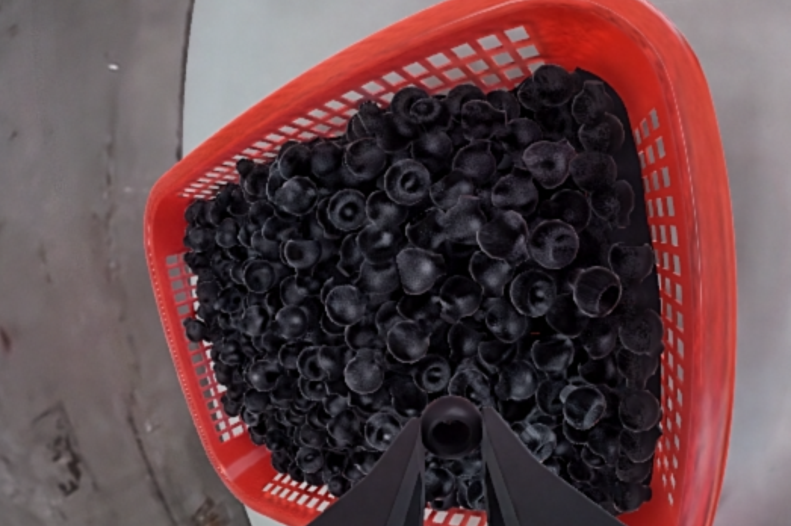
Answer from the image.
Would the red basket at (x=583, y=17) remain out ahead of the end effector after it moves 90 millimeters forward? Reply YES or NO. -> NO.
Looking at the wrist camera feed, what's the up/down separation between the red basket at (x=583, y=17) and the gripper's pointing line? -> Up 117 millimeters.
With respect to the gripper, is the red basket at (x=583, y=17) located on the left or on the right? -> Right.
